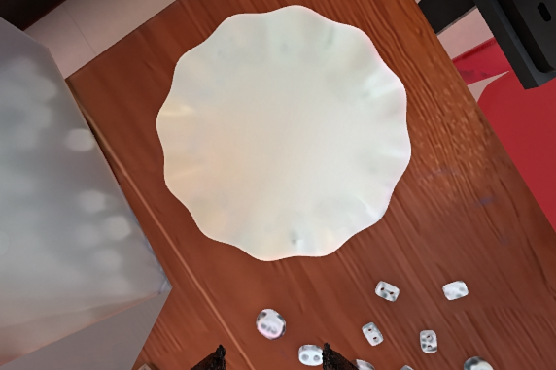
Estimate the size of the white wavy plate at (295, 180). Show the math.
Actual span ≈ 19.0 cm
Opposite edges: (237, 247), (330, 20)
Span in pixels = √((330 - 237)² + (247 - 20)²) = 245 px
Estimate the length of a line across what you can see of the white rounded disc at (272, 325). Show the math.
Actual span ≈ 2.8 cm
Opposite edges: (259, 312), (282, 335)
Span in pixels = √((282 - 259)² + (335 - 312)²) = 33 px
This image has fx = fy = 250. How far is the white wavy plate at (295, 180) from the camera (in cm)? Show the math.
Depth = focal length · actual span / span in pixels = 250 · 19.0 / 245 = 19.4 cm
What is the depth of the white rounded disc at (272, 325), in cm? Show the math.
Depth = focal length · actual span / span in pixels = 250 · 2.8 / 33 = 21.2 cm
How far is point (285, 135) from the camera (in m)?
0.207
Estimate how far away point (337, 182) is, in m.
0.205
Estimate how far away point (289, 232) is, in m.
0.203
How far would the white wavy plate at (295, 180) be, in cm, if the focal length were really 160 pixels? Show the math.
Depth = focal length · actual span / span in pixels = 160 · 19.0 / 245 = 12.4 cm
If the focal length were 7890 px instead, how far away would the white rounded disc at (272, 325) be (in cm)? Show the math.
Depth = focal length · actual span / span in pixels = 7890 · 2.8 / 33 = 669.5 cm
